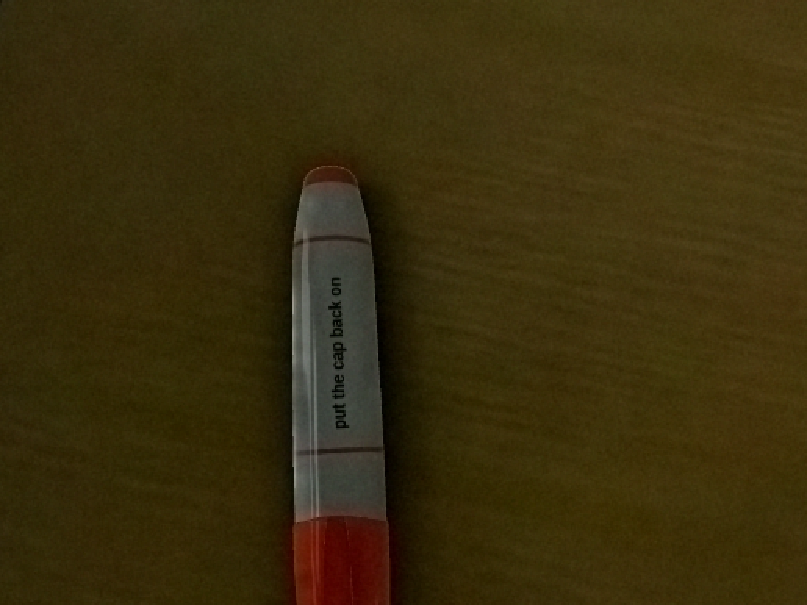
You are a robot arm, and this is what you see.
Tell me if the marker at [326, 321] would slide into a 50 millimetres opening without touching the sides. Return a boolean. True
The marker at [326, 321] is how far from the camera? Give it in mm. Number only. 170
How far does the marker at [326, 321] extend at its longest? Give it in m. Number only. 0.085
